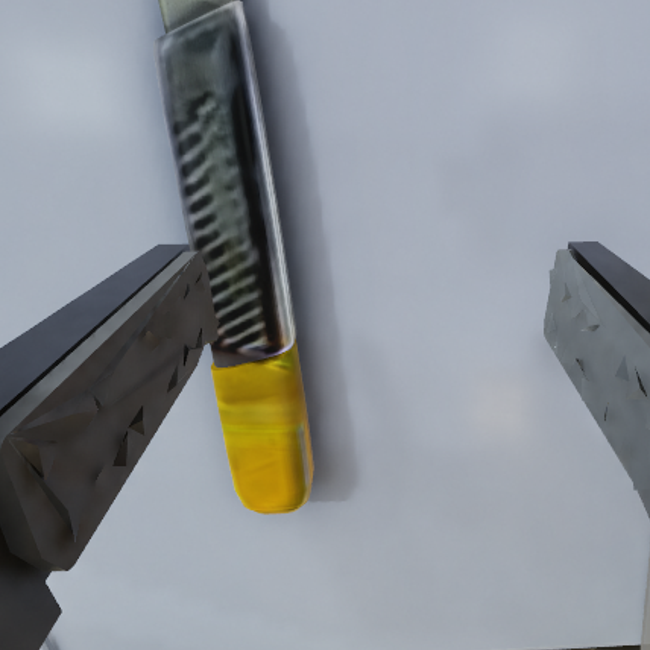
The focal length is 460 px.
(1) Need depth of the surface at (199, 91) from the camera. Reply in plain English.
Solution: I'd estimate 11.7 cm.
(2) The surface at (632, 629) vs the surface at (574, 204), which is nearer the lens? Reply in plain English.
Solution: The surface at (574, 204) is closer to the camera.
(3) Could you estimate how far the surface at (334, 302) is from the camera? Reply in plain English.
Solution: 15.3 cm, roughly.
